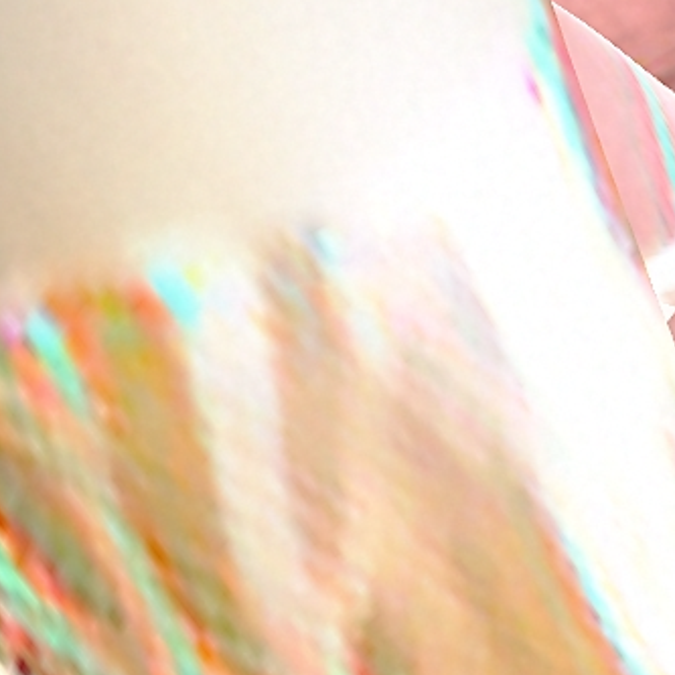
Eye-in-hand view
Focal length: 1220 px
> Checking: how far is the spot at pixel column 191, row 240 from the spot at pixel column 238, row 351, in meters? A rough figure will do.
About 0.01 meters.
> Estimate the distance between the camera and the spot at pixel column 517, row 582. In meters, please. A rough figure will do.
About 0.13 meters.
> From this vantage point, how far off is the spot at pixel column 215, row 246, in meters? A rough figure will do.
About 0.11 meters.
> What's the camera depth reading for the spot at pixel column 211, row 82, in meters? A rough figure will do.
About 0.10 meters.
